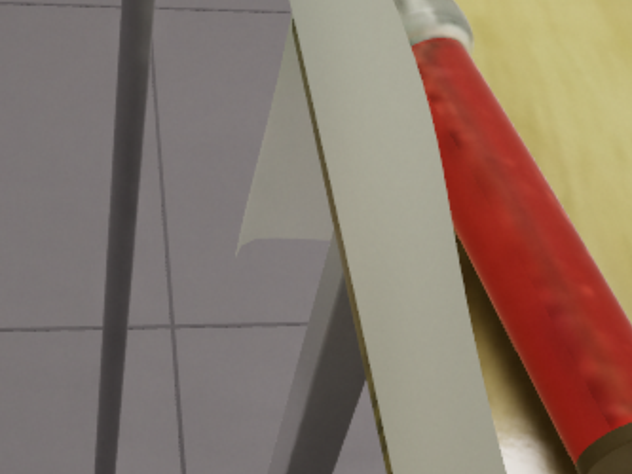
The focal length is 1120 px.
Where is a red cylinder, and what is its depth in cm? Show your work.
Position in the image: (496, 171)
Edges: (467, 253), (561, 205)
Size in the image = √((561 - 467)² + (253 - 205)²) = 106 px
Actual size ≈ 3.9 cm
Distance from the camera = focal length × actual size / size in the image = 1120 × 3.9 / 106 = 41.2 cm
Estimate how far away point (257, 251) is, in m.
1.409
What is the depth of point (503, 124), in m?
0.438
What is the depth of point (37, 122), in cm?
151.8
